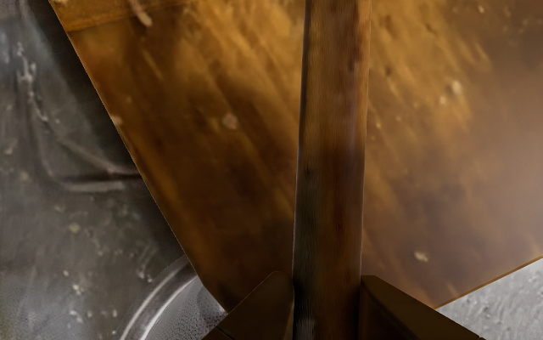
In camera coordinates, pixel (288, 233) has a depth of 6.8 inches.
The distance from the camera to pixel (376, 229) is 6.7 inches.
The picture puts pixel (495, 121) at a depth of 6.5 inches.
